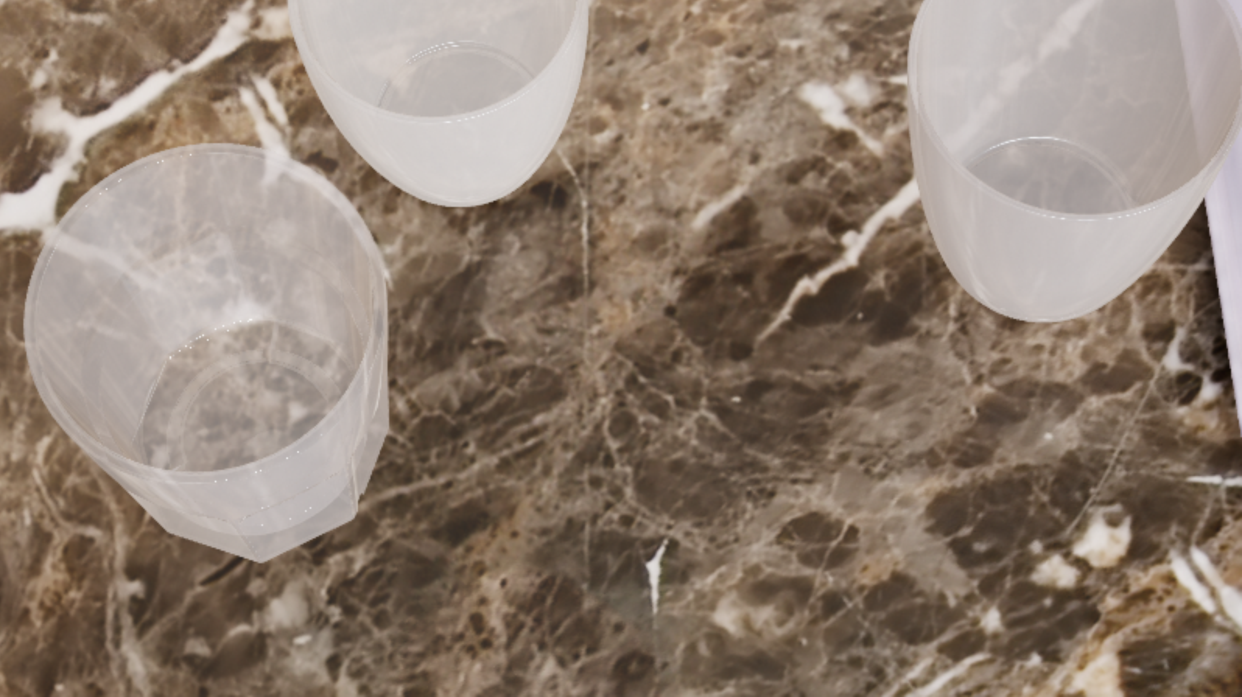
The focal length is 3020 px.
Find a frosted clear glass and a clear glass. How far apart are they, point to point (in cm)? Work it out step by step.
Frosted clear glass: pixel (1029, 128), depth: about 78.3 cm
Clear glass: pixel (184, 282), depth: about 75.1 cm
Offset across the image: about 22.0 cm
Depth offset = 78.3 - 75.1 = 3.2 cm
Straight-line distance = sqrt(offset across the image^2 + depth offset^2) = sqrt(22.0^2 + 3.2^2) = 22.2 cm
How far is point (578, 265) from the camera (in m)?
0.785
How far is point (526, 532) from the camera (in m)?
0.756
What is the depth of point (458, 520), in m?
0.759
